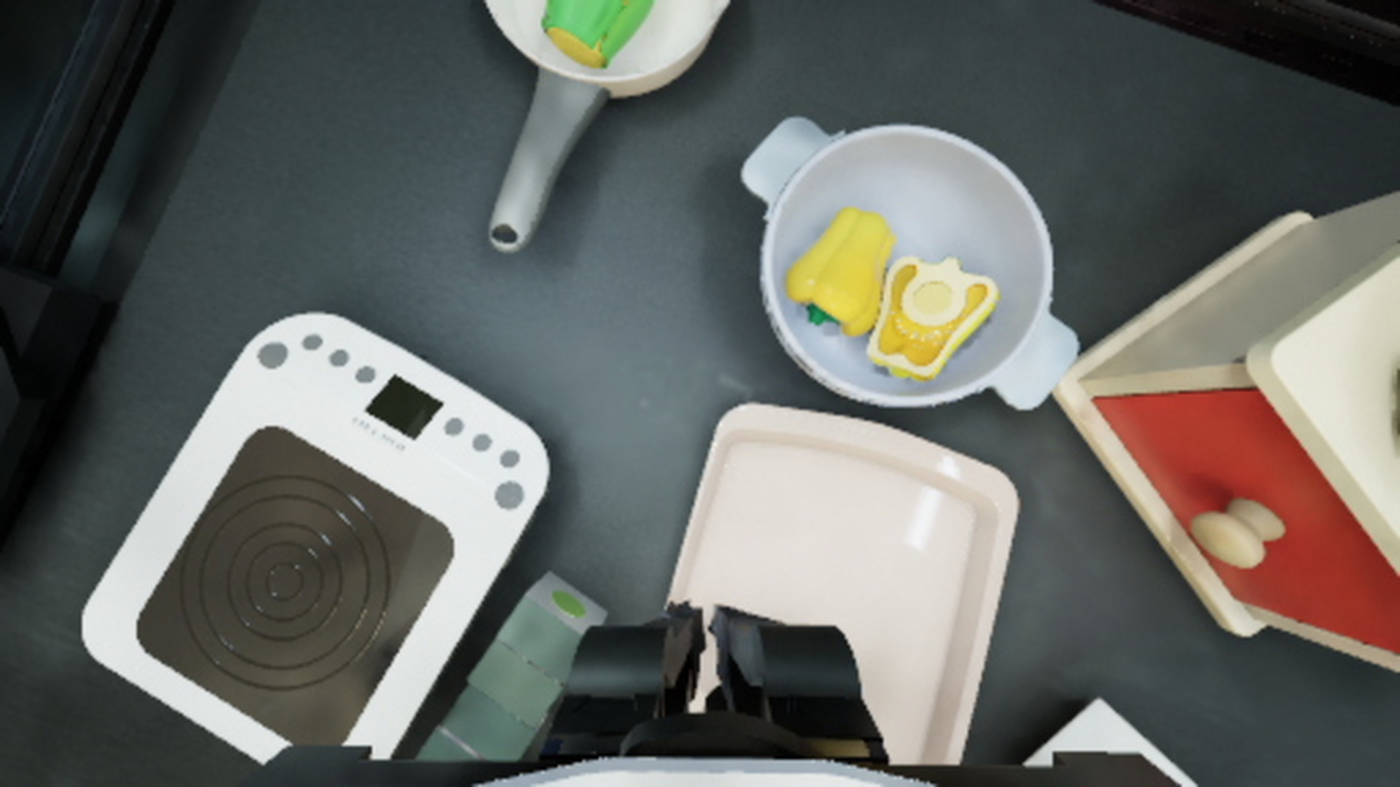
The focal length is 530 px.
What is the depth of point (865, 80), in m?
0.277
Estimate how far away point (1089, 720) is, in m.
0.233
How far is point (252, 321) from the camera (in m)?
0.274
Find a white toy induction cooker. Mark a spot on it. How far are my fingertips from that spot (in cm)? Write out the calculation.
Where the fingertips would meet: pixel (707, 622), depth ≈ 18.4 cm
White toy induction cooker: pixel (403, 531), depth ≈ 23.4 cm
Ahead = object depth - fingertip depth = 23.4 - 18.4 = 5.0 cm
Right of the fingertips ≈ -13.3 cm
Down from the fingertips ≈ -1.9 cm
Total distance = sqrt(ahead^2 + right^2 + down^2) = sqrt(5.0^2 + (-13.3)^2 + (-1.9)^2) = 14.3 cm
